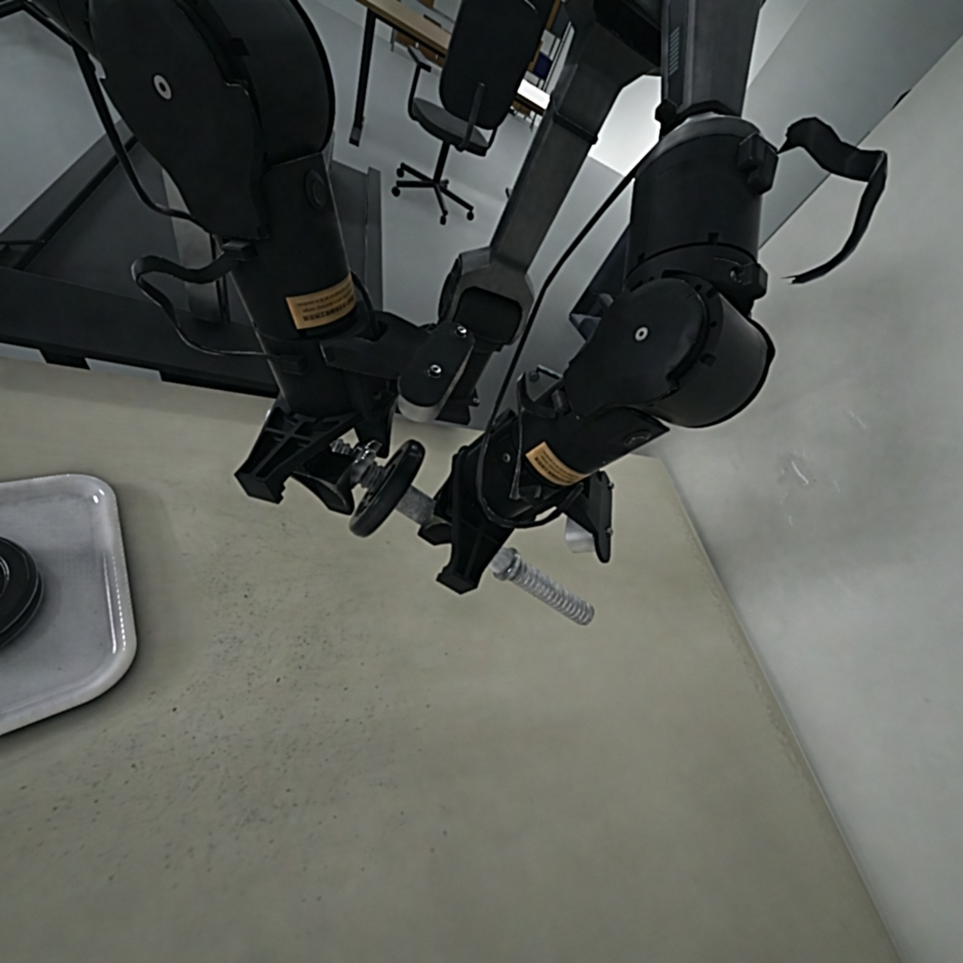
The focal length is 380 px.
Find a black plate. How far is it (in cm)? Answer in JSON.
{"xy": [410, 460], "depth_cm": 29.0}
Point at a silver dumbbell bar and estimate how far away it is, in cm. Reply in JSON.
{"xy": [506, 564], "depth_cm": 35.2}
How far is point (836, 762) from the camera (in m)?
0.48
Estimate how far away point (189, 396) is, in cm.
43.9
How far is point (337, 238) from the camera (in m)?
0.19
